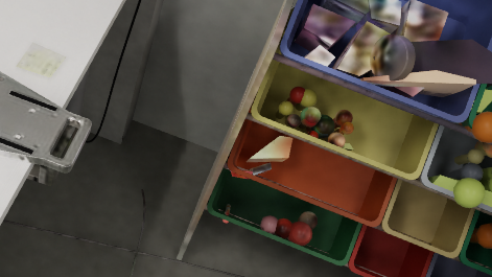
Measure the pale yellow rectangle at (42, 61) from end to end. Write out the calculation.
Physical size ~ 7.3 cm
Endpoints: (24, 54), (57, 68)
Size in the image = sqrt((57 - 24)**2 + (68 - 54)**2) = 36 px
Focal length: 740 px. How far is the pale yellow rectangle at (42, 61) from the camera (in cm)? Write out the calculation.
Depth = focal length * physical size / size in the image = 740 * 7.3 / 36 = 150.1 cm
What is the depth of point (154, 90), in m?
2.293
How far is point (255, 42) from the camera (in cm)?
203.0
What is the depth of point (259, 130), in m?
1.965
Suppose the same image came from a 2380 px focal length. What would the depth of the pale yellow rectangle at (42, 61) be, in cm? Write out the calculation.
Depth = focal length * physical size / size in the image = 2380 * 7.3 / 36 = 482.6 cm
